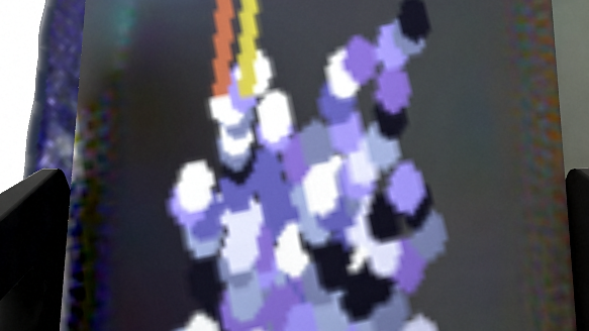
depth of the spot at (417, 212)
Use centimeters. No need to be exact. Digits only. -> 8
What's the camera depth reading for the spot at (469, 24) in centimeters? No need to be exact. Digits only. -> 9
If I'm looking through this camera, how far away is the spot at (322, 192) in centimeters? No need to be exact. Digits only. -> 8
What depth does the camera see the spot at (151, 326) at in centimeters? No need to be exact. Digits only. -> 8
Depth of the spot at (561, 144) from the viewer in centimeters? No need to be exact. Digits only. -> 9
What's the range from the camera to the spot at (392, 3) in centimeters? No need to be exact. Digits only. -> 9
